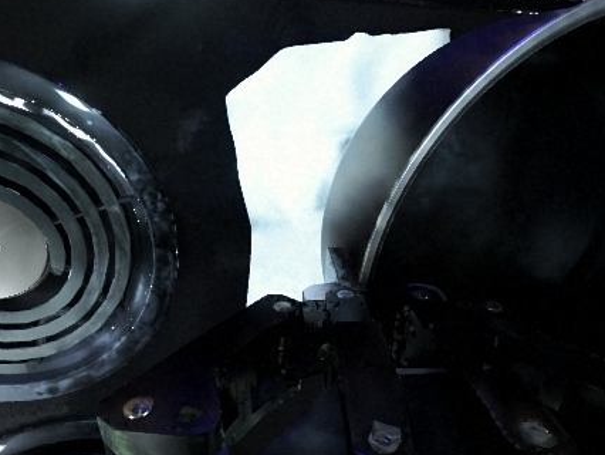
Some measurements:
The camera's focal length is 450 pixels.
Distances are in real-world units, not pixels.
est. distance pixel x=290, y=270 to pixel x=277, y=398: 0.153 m
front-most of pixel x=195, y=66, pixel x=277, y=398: Pixel x=277, y=398
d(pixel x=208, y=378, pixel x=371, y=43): 0.203 m
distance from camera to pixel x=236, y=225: 0.260 m
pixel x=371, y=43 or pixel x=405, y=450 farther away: Pixel x=371, y=43
